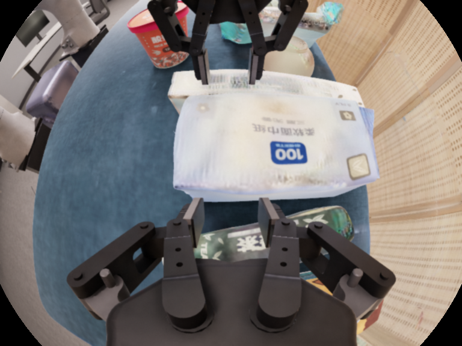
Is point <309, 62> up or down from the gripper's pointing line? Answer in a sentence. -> In the gripper frame, pointing straight at point <309, 62> requires the gripper to move up.
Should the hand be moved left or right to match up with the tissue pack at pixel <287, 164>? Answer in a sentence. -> To line up with the tissue pack at pixel <287, 164>, the gripper must shift right.
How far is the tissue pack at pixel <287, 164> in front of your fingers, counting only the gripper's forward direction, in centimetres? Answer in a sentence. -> The forward distance from the fingertips along the approach axis to the tissue pack at pixel <287, 164> is 2.5cm.
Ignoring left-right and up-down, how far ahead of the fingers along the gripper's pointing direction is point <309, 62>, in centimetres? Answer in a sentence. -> The fingertips would come level with point <309, 62> after a forward move of 18.0cm.
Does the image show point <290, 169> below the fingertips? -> No.
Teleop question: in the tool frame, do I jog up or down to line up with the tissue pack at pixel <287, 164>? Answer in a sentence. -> In gripper coordinates, pointing straight at the tissue pack at pixel <287, 164> requires the gripper to move up.
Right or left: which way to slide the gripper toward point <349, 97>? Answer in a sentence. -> In the photo, point <349, 97> is found to the right of the gripper.
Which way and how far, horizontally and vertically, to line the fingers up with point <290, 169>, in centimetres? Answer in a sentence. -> The alignment correction needed for point <290, 169> in the gripper's frame is 5.2cm right and 2.9cm up.
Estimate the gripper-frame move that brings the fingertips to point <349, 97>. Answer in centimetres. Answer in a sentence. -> In the end effector's own frame, reaching point <349, 97> takes a move of 16.3cm right, 11.6cm up and 8.7cm forward.
